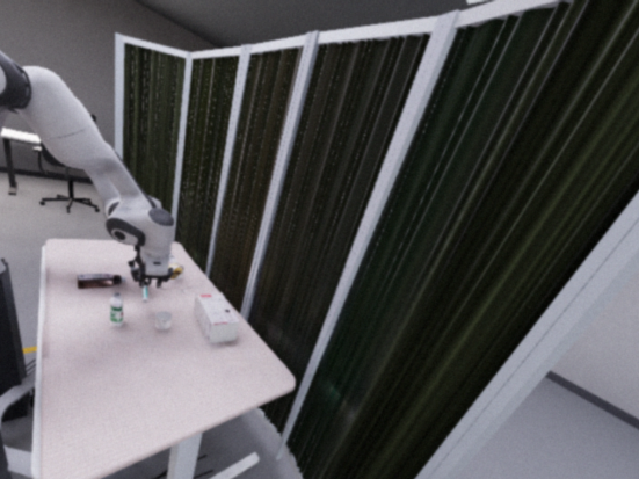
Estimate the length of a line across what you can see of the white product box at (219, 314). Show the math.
True span ~ 13.2 cm
Endpoints: (199, 324), (231, 309)
Apparent span = sqrt((231 - 199)**2 + (324 - 309)**2) = 35 px
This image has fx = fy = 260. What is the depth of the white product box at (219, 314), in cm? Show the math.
Distance from the camera = focal length * true span / apparent span = 260 * 13.2 / 35 = 98.1 cm
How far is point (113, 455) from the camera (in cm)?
54.1
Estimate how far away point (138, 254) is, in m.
1.012
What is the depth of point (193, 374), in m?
0.778
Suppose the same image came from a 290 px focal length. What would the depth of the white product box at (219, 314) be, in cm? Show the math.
Distance from the camera = focal length * true span / apparent span = 290 * 13.2 / 35 = 109.4 cm
